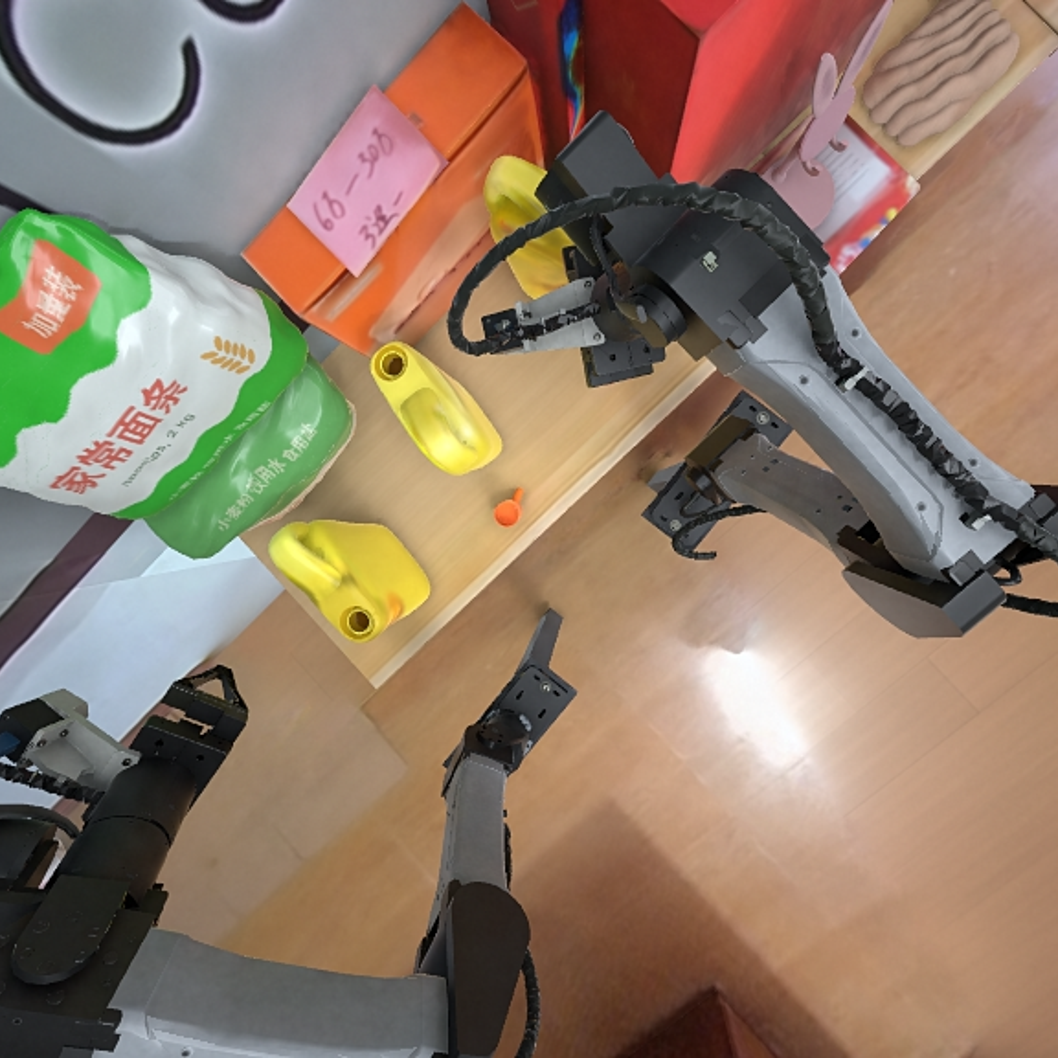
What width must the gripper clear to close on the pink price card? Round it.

For the pink price card, the width is 4 inches.

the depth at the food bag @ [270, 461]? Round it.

The estimated depth of the food bag @ [270, 461] from the camera is 23 inches.

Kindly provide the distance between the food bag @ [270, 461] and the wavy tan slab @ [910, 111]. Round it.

The food bag @ [270, 461] and the wavy tan slab @ [910, 111] are 34 inches apart.

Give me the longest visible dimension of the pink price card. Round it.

The estimate for the length of the pink price card is 5 inches.

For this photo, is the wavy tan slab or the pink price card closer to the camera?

Between the wavy tan slab and the pink price card, the one that comes first in depth is the pink price card.

